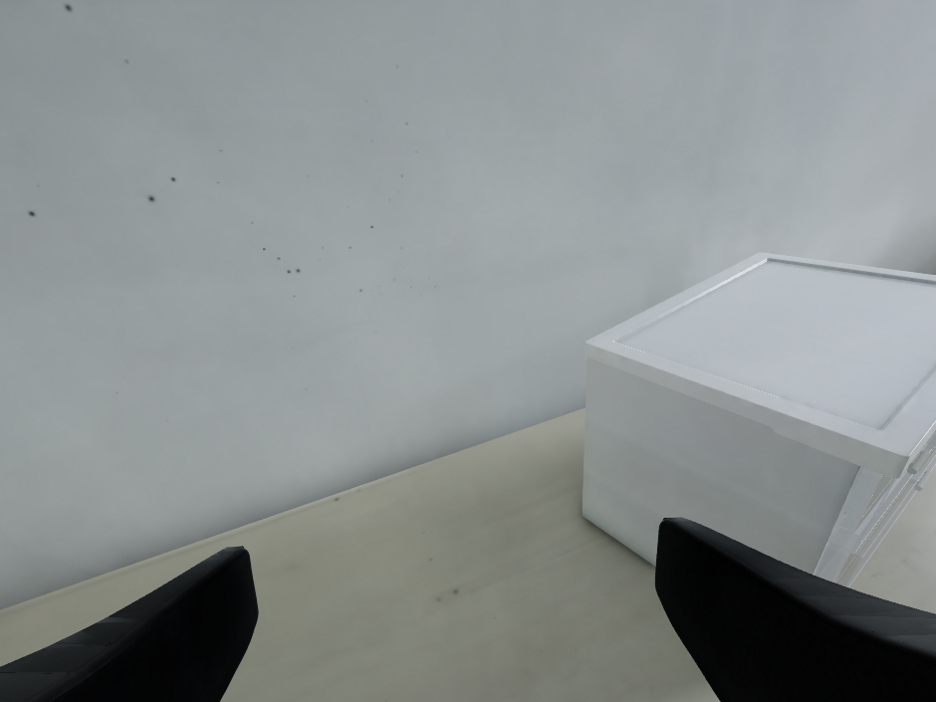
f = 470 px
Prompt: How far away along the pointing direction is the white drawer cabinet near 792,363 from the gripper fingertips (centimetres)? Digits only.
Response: 26.8

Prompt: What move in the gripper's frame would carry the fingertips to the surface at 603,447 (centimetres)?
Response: right by 16.6; down by 9.8; forward by 35.8

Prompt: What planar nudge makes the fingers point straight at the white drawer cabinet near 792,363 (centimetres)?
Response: right by 28.6; up by 0.6

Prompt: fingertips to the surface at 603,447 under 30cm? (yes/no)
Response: No.

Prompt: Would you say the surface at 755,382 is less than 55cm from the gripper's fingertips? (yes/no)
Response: Yes.

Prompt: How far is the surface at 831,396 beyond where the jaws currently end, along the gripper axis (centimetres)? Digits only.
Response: 22.0

